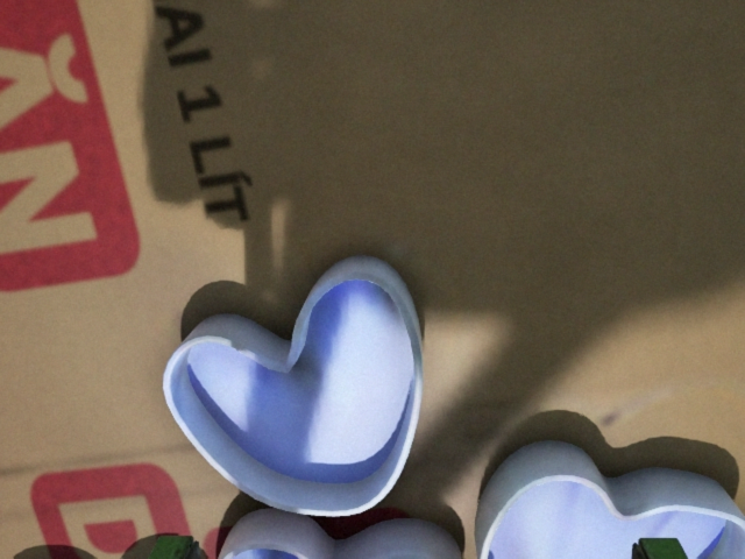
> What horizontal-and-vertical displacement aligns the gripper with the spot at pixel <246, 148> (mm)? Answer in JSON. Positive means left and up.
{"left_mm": 48, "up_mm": 79}
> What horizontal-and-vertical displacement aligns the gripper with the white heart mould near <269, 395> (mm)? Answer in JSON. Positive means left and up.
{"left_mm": 44, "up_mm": 3}
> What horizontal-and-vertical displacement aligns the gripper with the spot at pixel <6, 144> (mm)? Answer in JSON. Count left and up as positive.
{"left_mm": 118, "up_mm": 79}
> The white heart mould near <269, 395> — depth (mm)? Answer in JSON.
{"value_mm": 209}
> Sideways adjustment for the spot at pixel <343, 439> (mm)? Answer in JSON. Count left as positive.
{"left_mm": 21}
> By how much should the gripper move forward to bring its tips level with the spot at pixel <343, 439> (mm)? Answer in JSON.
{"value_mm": 61}
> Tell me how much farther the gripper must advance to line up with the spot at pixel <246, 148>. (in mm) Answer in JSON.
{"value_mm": 66}
